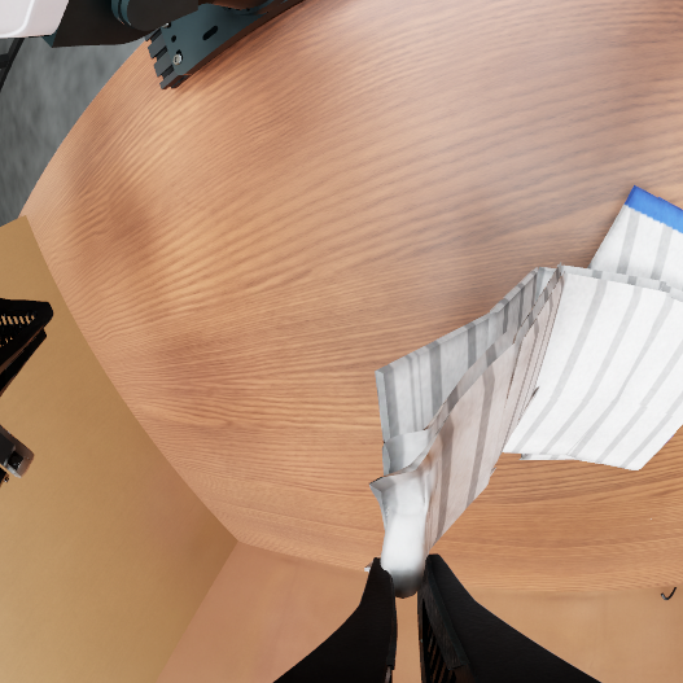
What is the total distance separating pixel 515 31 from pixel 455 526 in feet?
1.592

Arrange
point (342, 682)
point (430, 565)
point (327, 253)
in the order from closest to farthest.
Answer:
point (342, 682)
point (430, 565)
point (327, 253)

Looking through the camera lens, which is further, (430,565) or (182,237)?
(182,237)

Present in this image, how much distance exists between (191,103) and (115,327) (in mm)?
353

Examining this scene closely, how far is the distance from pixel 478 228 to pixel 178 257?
0.289 meters

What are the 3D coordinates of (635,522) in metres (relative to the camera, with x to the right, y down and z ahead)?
(0.315, 0.199, 0.301)

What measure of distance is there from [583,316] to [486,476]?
105 mm

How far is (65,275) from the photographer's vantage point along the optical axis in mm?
504

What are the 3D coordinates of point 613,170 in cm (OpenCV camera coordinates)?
(15.9, -10.5, 17.5)

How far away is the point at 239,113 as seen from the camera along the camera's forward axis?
0.258m

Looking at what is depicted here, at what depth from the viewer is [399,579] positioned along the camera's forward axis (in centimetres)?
9.5

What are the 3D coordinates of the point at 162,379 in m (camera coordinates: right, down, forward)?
(-0.256, 0.052, 0.511)

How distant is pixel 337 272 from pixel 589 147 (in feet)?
0.663

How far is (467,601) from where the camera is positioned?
7.4 cm

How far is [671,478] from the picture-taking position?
0.256 metres

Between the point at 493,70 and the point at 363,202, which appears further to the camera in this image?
the point at 363,202

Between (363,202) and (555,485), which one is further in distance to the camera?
(555,485)

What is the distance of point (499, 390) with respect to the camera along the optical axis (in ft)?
0.437

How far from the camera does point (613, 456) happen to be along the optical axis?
10.12 inches

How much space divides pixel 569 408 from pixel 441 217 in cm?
16.0

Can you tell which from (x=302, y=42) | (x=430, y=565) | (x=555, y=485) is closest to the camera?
(x=430, y=565)

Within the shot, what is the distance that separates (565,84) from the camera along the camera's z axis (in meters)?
0.162

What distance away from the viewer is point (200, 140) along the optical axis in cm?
28.5
